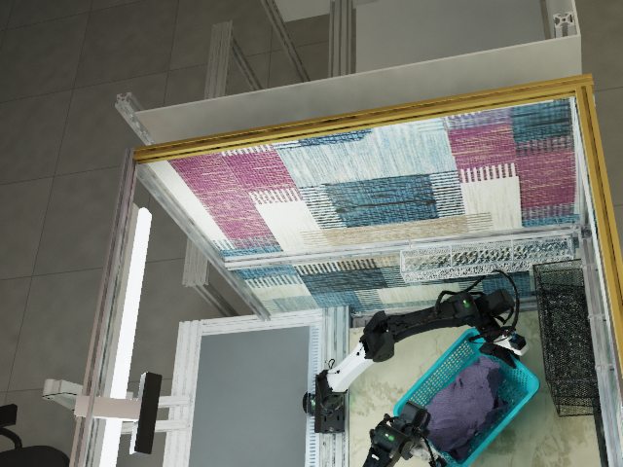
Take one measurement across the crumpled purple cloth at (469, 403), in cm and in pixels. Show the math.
Physical size ~ 27.3 cm
Edges: (433, 444), (498, 371)
Size in the image = sqrt((498 - 433)**2 + (444 - 371)**2) = 98 px
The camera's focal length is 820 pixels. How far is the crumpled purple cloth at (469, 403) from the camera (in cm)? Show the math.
Depth = focal length * physical size / size in the image = 820 * 27.3 / 98 = 228.4 cm
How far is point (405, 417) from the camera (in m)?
2.06
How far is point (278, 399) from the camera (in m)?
2.57
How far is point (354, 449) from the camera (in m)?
2.42
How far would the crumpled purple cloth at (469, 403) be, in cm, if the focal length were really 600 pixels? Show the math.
Depth = focal length * physical size / size in the image = 600 * 27.3 / 98 = 167.1 cm
